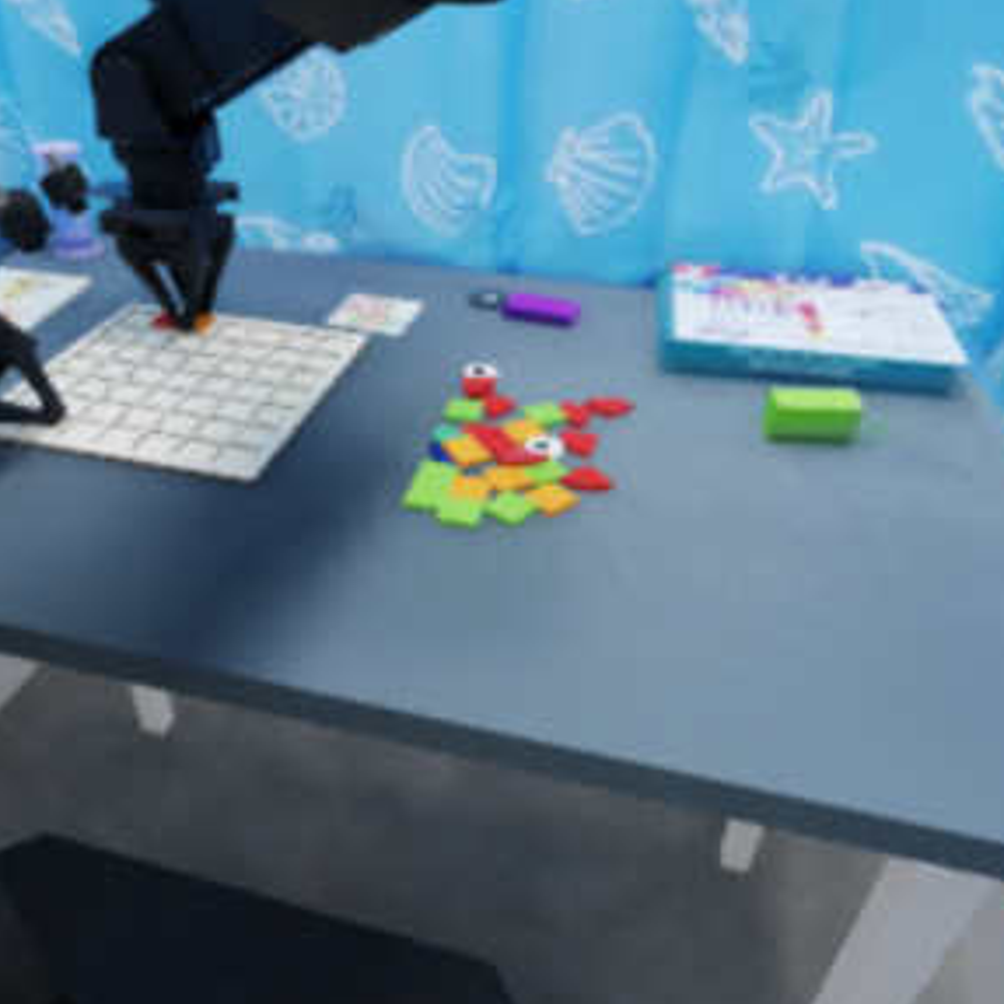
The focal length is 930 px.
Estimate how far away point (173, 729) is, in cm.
139.9
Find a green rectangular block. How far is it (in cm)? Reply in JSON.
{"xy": [806, 411], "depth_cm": 63.1}
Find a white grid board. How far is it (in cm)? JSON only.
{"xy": [236, 432], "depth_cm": 63.7}
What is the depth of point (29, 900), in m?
0.906
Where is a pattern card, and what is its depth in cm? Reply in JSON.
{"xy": [376, 313], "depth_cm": 79.8}
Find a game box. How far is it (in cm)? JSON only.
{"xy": [869, 334], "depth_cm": 72.4}
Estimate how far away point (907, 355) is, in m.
0.695
